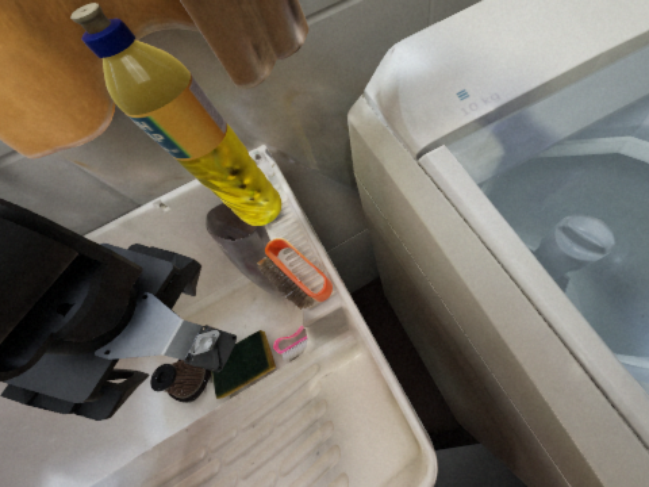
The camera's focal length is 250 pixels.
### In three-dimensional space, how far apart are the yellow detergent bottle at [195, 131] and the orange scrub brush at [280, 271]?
That's roughly 16 cm.

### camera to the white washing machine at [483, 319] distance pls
Roughly 22 cm.

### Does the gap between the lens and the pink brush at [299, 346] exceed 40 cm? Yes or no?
yes

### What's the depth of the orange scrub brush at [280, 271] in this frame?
31 cm or so.

